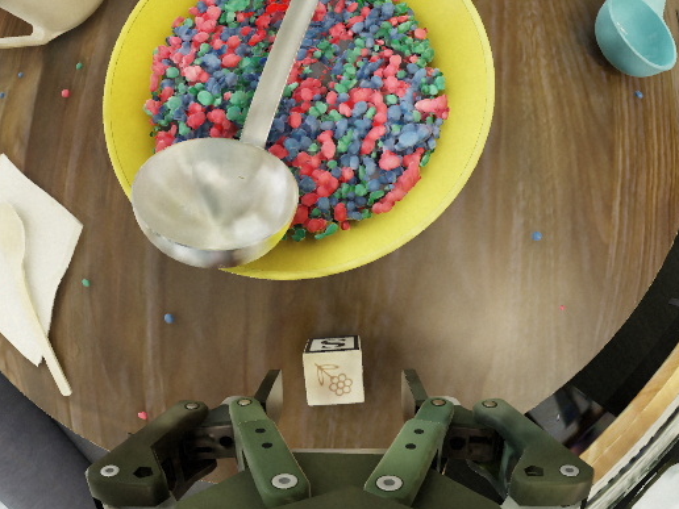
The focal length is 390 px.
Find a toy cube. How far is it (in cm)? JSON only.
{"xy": [328, 370], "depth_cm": 19.3}
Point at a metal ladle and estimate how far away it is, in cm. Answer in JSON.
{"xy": [182, 204], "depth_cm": 16.3}
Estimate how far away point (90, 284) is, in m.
0.222
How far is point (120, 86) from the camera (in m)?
0.154
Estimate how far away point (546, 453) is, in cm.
9.3
